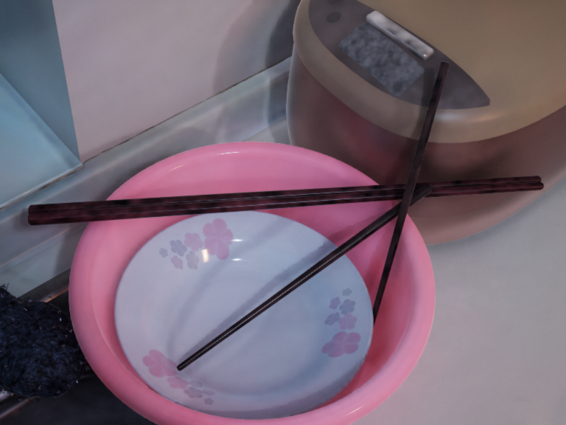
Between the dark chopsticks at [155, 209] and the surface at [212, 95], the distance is twenty-one centimetres.
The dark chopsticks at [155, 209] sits seventy-five centimetres from the camera.
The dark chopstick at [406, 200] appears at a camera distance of seventy-five centimetres.
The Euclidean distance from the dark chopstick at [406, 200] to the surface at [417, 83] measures nine centimetres.
